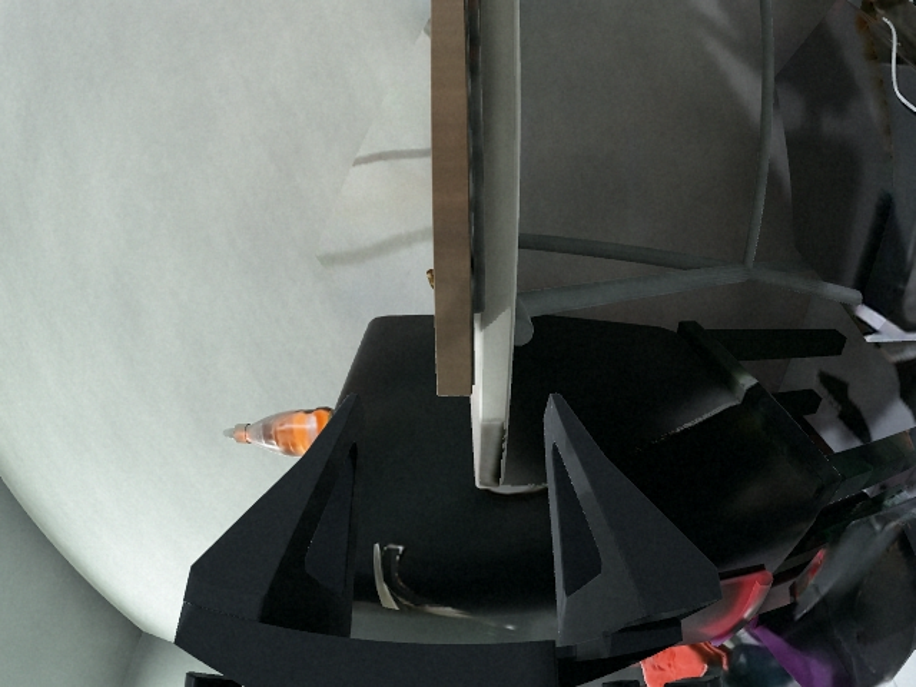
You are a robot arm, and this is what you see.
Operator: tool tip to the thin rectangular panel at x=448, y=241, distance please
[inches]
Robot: Approximately 2.1 inches
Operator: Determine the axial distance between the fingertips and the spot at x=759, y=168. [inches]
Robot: Approximately 11.4 inches
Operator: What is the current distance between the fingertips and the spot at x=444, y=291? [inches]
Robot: Approximately 1.4 inches
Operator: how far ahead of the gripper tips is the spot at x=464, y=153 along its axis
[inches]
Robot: Approximately 1.9 inches
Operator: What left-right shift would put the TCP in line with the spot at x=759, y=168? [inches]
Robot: 12.9 inches right
